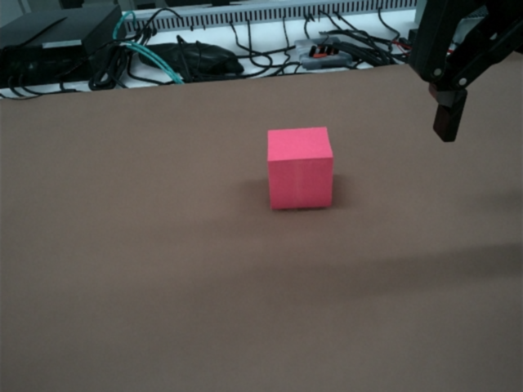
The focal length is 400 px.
The true width of the red block located at 291,160 is 6.1 cm.
The distance between the lens and the red block located at 291,160 is 37.3 cm.
